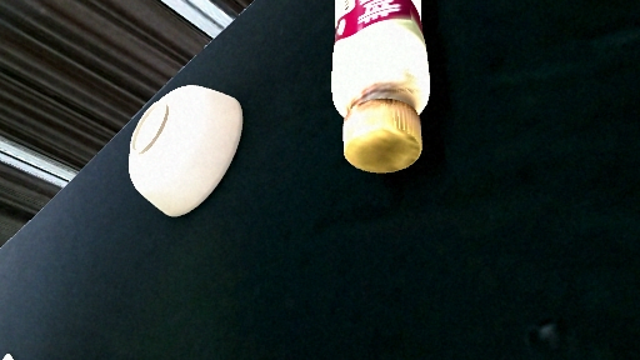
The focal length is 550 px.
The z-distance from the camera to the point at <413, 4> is 314 millimetres.
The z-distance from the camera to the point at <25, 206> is 1230 millimetres.
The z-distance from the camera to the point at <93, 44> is 1076 millimetres.
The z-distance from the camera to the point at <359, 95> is 283 millimetres.
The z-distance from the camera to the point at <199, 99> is 442 millimetres.
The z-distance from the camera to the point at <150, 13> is 1055 millimetres.
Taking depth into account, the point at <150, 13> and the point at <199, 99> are 703 millimetres apart.
